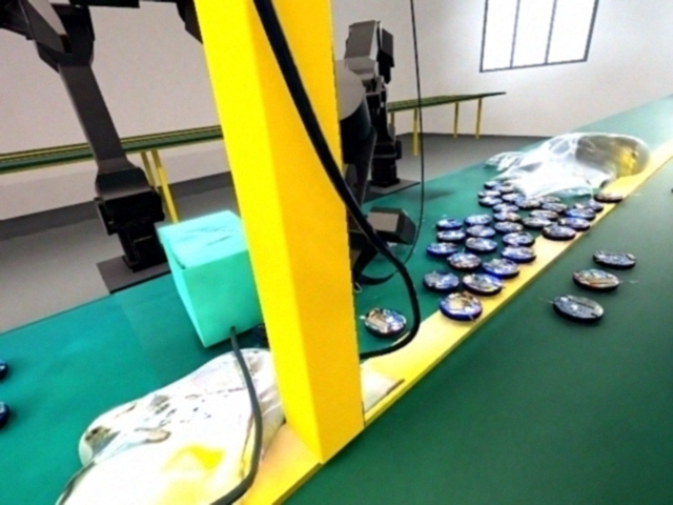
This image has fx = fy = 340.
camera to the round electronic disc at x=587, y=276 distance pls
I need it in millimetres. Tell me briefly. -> Approximately 424 mm.
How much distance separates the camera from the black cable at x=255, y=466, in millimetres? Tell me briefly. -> The black cable at x=255, y=466 sits about 195 mm away.
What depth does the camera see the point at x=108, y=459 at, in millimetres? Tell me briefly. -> Roughly 217 mm.
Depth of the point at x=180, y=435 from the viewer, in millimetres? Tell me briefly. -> Close to 239 mm.
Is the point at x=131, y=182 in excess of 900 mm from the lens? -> nope
